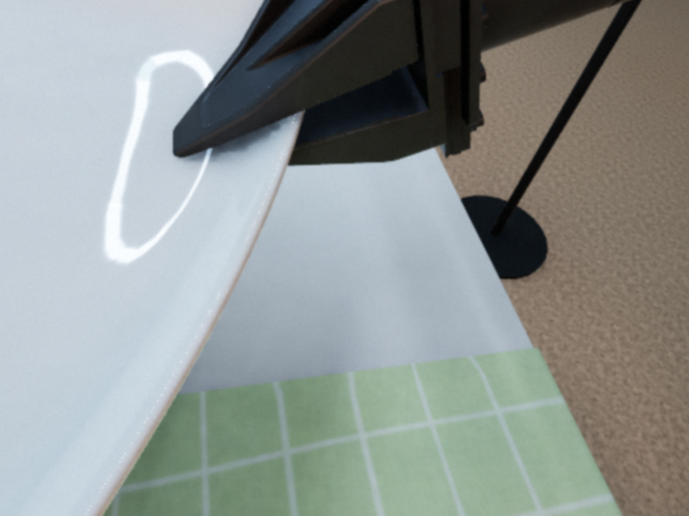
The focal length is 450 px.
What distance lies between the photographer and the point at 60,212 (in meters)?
0.12

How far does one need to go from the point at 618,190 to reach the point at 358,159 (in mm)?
1712

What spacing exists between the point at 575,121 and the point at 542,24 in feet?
6.27

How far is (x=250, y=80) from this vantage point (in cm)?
13.8

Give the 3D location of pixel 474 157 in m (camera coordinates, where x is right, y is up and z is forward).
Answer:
(0.459, 0.356, 1.586)

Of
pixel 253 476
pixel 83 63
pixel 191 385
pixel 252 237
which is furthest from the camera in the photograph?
pixel 191 385

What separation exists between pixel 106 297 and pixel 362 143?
0.09 m

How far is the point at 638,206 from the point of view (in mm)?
1529

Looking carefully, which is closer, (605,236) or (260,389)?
(260,389)

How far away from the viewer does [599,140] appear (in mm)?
1736

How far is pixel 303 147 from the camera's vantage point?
0.469 feet

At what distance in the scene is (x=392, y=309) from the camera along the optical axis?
0.936ft

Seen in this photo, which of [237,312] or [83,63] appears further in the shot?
[237,312]

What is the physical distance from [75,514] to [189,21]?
0.577 ft

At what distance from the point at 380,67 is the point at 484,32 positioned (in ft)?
0.16

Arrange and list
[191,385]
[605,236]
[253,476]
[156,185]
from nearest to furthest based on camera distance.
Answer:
[156,185]
[253,476]
[191,385]
[605,236]

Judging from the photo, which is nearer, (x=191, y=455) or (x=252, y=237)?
(x=252, y=237)

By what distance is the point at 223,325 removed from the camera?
265 mm

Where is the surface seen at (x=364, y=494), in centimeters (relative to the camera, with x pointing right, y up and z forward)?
(0.9, -11.5, 21.9)

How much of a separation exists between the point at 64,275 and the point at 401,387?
19.1 centimetres

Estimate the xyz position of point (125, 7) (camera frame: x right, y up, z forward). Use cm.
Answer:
(-9.2, 10.5, 18.1)

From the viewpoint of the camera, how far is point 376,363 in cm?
26.2

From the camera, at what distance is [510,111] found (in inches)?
70.42
